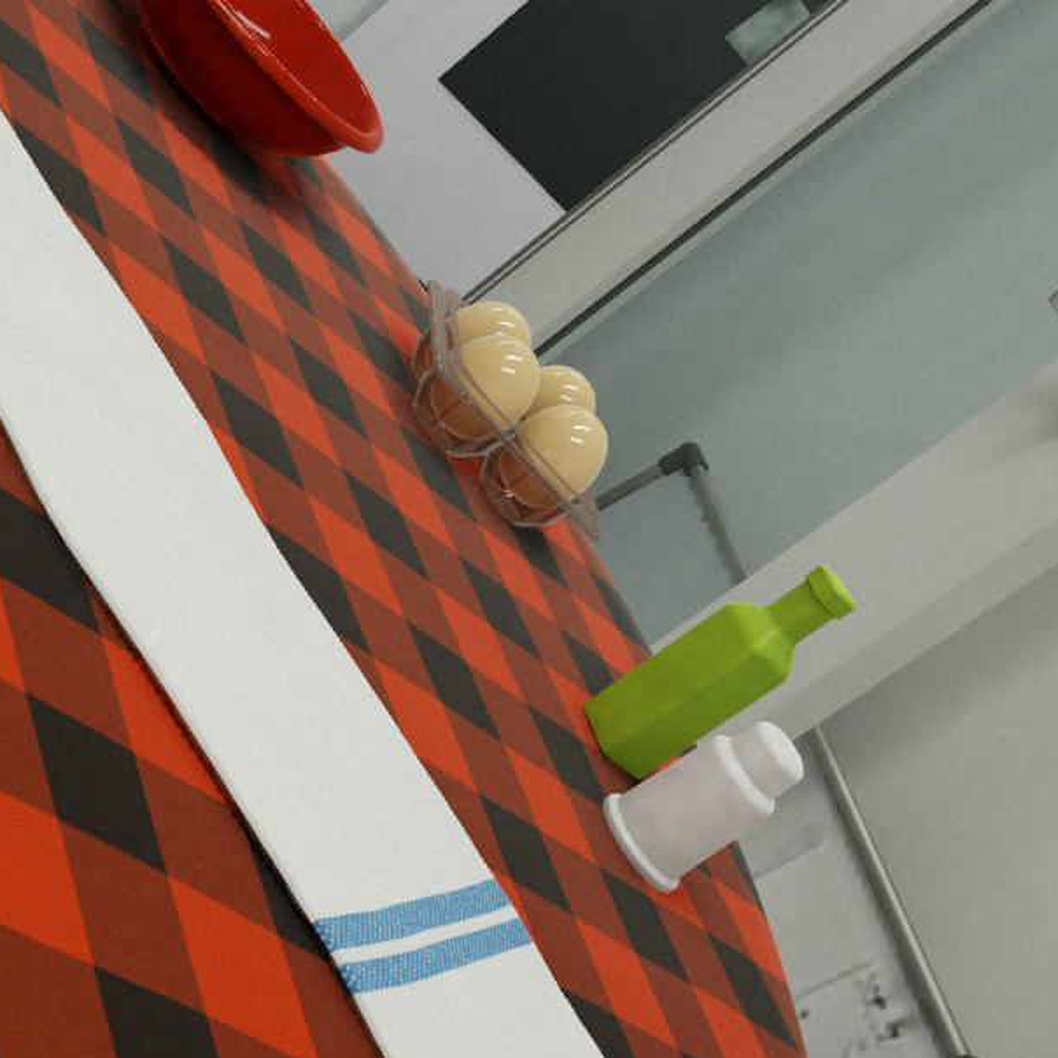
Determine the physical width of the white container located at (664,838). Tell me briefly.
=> Best guess: 3.7 centimeters.
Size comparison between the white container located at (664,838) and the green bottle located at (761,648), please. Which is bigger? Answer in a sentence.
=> That's the green bottle.
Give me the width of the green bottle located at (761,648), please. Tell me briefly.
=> Around 3.9 centimeters across.
